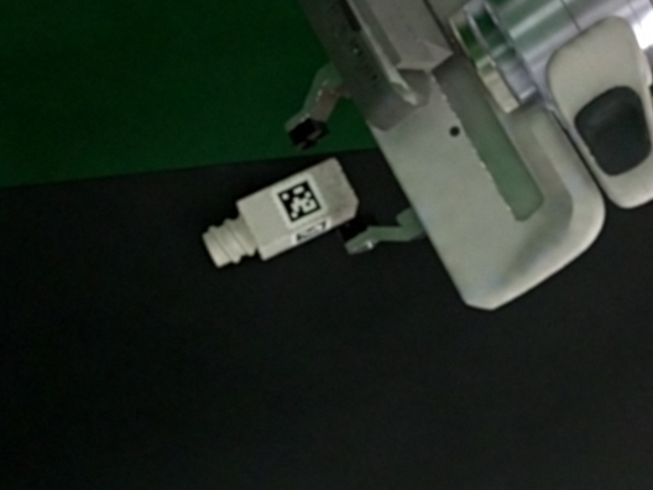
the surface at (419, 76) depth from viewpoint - 22.2cm
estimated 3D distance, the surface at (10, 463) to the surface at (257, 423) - 13.9cm
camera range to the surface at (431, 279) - 33.3cm
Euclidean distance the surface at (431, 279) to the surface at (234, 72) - 49.6cm
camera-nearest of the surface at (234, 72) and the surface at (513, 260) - the surface at (513, 260)
